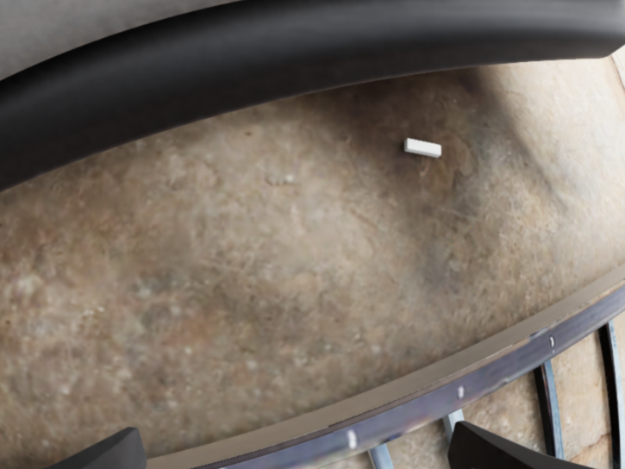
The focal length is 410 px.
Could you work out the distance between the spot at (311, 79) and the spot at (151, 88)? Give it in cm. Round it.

7

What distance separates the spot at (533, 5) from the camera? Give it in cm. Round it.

18

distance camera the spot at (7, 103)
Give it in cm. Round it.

13

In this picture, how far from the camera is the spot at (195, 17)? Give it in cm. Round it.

14

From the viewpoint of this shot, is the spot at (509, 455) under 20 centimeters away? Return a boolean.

true

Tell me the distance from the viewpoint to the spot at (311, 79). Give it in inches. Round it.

7

